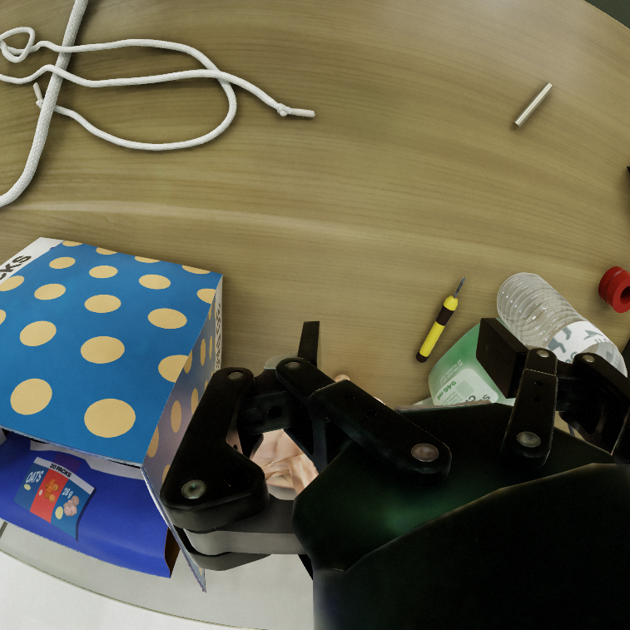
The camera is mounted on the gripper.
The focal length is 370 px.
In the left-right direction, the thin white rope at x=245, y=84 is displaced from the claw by 10.0 centimeters to the left.
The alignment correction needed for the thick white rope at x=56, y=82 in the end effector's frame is 28.6 centimeters to the left and 19.1 centimeters up.
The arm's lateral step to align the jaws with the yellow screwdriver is 7.6 centimeters to the right.
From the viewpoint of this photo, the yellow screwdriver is 36.6 centimeters away.
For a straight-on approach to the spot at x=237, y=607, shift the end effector 14.9 centimeters to the left and 33.8 centimeters down.
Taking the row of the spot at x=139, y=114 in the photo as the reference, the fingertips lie below it.
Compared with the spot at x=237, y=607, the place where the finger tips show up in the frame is higher.
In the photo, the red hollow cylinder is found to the right of the gripper.
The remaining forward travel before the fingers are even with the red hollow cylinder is 14.9 centimeters.
